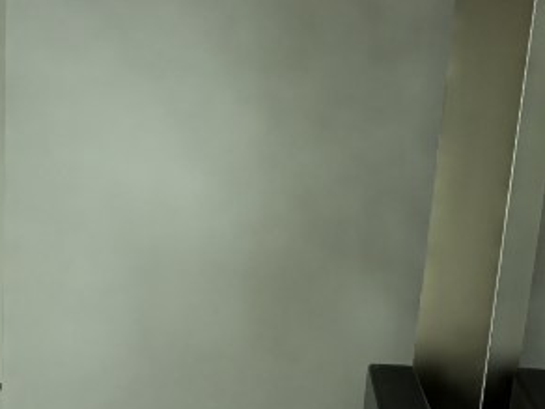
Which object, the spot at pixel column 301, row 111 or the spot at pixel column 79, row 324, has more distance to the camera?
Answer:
The spot at pixel column 79, row 324.
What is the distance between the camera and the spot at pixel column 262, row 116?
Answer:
21.1 cm.
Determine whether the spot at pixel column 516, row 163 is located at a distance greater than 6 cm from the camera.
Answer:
Yes.
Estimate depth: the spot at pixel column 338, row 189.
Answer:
20.3 cm.
